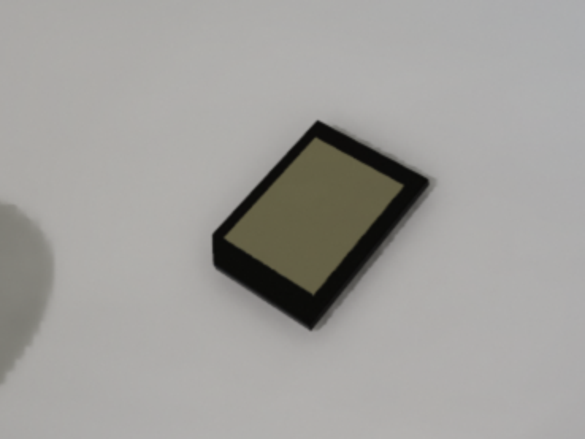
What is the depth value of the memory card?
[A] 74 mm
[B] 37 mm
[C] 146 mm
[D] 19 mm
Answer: [C]
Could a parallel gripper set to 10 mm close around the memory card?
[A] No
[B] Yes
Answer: [A]
